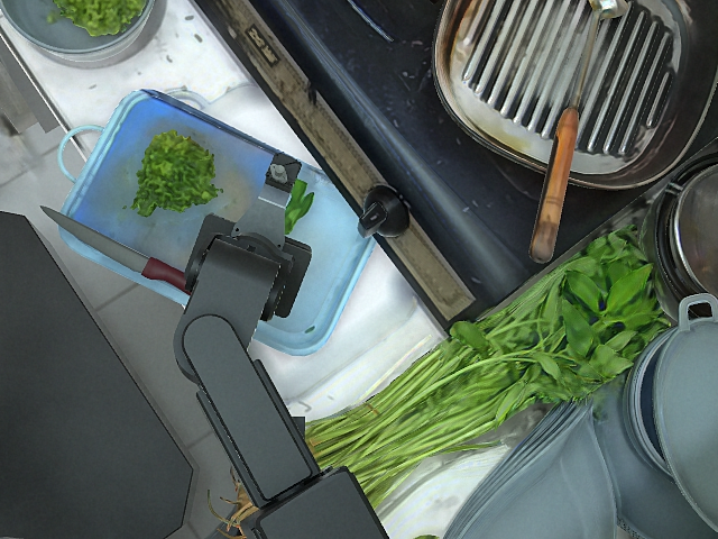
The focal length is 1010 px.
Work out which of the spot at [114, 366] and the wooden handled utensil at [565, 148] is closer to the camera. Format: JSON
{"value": "wooden handled utensil at [565, 148]"}
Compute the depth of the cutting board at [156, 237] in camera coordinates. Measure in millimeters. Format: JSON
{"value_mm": 1025}
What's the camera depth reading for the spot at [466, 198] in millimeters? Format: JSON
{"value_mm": 974}
